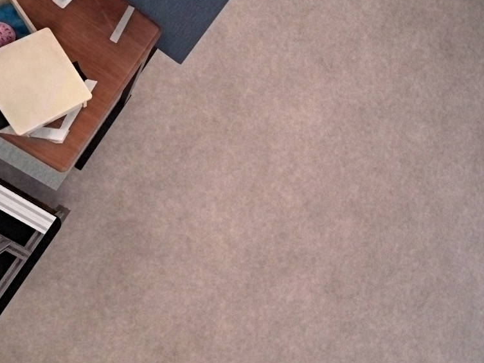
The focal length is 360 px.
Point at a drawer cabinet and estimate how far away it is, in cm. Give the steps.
Pixel: (9, 70)
Endpoints: (10, 43), (46, 124)
Size in pixels = sqrt((46 - 10)**2 + (124 - 43)**2) = 89 px
Real size ~ 15.3 cm
Depth = focal length * real size / size in pixels = 360 * 15.3 / 89 = 61.9 cm
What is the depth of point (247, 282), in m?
1.582
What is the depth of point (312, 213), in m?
1.703
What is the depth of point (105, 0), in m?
0.787
